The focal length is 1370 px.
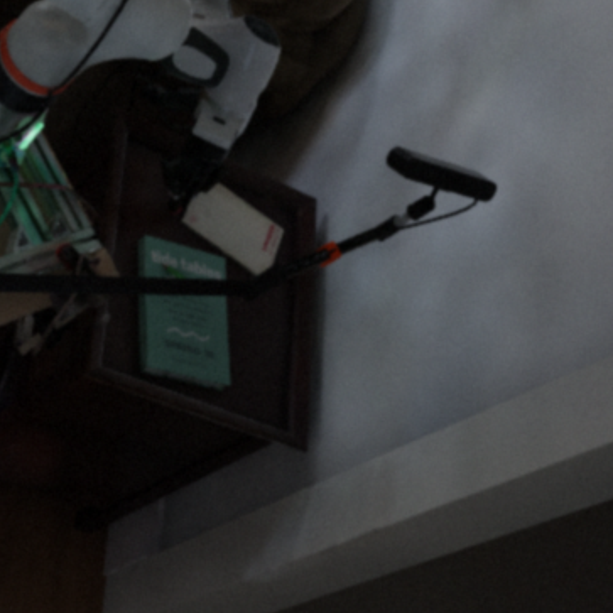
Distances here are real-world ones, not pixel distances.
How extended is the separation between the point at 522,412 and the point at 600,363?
0.14m

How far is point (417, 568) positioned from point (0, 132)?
70.07 inches

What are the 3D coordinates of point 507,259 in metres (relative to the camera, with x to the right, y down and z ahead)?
(0.300, -0.070, 2.093)

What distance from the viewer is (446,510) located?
2.02 metres

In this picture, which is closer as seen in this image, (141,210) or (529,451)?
(529,451)

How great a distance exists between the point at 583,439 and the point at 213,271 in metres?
0.74

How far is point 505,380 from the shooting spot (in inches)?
78.70

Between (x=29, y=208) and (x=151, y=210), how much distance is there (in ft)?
1.09

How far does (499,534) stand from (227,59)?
0.83 m

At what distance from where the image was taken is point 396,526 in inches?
82.24

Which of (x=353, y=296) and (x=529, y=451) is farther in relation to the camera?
(x=353, y=296)

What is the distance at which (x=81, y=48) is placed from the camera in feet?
5.92

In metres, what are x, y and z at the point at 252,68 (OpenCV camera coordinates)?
(-0.084, -0.366, 2.120)

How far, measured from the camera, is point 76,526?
107.19 inches

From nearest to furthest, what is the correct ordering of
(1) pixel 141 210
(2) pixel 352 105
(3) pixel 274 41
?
(3) pixel 274 41, (1) pixel 141 210, (2) pixel 352 105

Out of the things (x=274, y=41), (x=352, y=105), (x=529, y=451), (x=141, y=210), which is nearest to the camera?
(x=529, y=451)

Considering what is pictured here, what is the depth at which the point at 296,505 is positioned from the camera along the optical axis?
2.30 m

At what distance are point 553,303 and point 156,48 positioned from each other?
666 mm

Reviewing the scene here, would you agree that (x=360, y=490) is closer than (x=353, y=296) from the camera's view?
Yes

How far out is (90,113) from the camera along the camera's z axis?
2735mm

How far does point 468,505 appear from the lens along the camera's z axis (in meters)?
2.00

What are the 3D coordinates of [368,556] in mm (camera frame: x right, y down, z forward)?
(101, 403, 2212)

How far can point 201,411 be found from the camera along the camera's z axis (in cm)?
216.6
